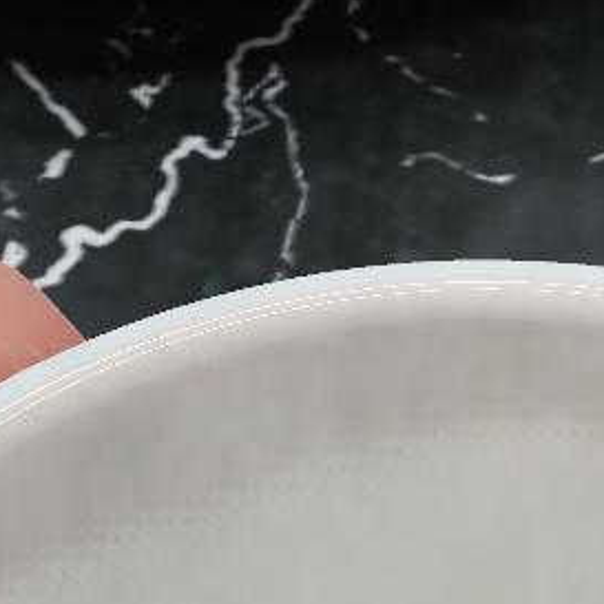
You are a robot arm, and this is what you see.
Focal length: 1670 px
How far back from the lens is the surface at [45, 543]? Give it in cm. 7 cm
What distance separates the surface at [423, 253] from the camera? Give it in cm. 19 cm
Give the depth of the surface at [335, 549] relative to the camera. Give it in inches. 3 in
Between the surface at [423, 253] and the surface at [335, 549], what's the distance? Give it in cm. 11 cm
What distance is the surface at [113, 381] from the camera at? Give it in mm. 70 mm
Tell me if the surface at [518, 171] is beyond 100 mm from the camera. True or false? true
